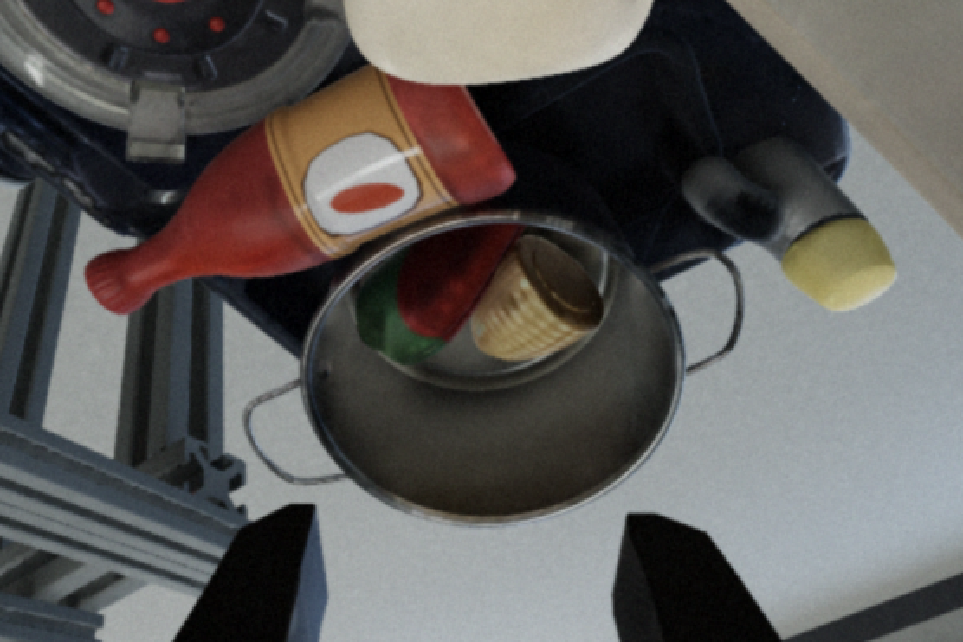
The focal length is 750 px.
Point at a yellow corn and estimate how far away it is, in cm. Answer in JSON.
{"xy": [562, 295], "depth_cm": 21.4}
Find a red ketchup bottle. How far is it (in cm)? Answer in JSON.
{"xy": [297, 156], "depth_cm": 15.7}
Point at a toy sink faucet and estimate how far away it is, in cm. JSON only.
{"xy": [787, 191], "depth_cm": 20.0}
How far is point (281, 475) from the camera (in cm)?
20.8
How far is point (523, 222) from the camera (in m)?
0.165
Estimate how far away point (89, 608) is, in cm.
37.3
